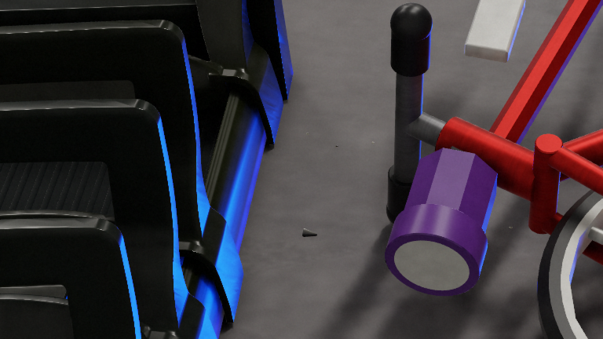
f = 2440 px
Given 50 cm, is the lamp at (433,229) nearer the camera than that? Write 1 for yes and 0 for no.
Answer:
0
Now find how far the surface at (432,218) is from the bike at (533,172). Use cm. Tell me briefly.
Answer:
About 3.4 cm.
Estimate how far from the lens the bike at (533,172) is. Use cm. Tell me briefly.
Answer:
It's 61.3 cm away.
